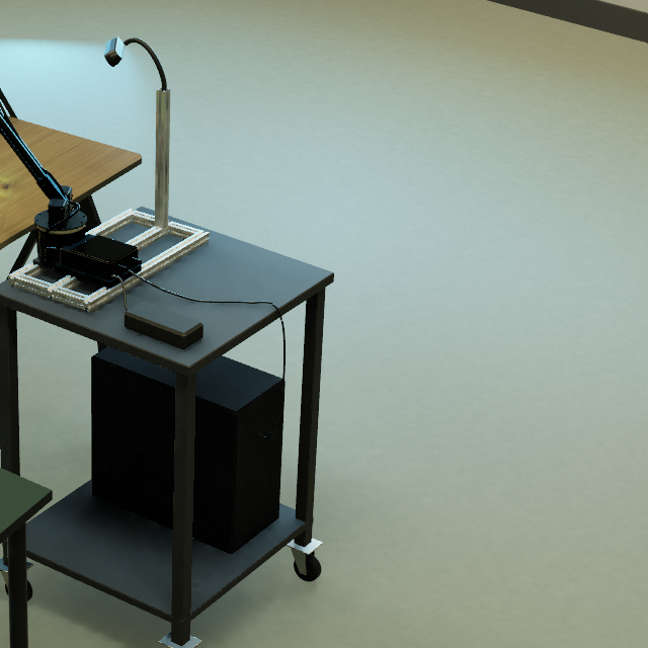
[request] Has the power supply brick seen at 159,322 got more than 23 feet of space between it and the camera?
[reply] no
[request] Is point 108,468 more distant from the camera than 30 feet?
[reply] no
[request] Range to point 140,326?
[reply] about 13.0 feet
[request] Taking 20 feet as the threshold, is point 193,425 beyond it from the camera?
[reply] no
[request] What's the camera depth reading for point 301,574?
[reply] about 14.9 feet
